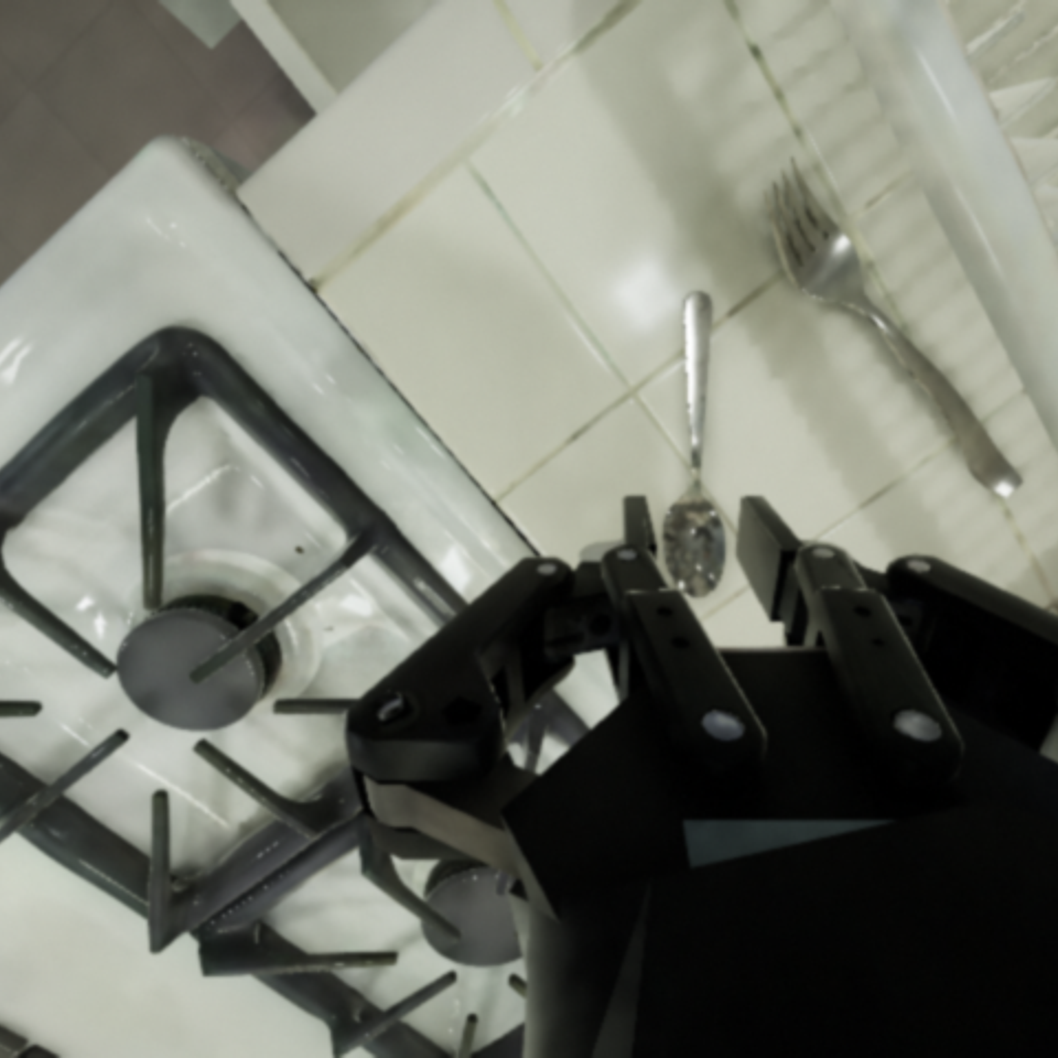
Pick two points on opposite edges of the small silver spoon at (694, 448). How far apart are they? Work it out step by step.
Actual size: about 13.4 cm
Opposite edges: (694, 290), (694, 597)
Size in pixels = 597 - 290 = 307 px
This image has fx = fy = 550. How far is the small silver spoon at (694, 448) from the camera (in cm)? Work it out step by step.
Depth = focal length * actual size / size in pixels = 550 * 13.4 / 307 = 24.0 cm
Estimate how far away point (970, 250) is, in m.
0.129
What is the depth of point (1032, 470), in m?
0.263
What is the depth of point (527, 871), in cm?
6.4
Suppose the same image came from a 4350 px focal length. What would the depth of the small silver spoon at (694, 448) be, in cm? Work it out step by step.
Depth = focal length * actual size / size in pixels = 4350 * 13.4 / 307 = 189.9 cm
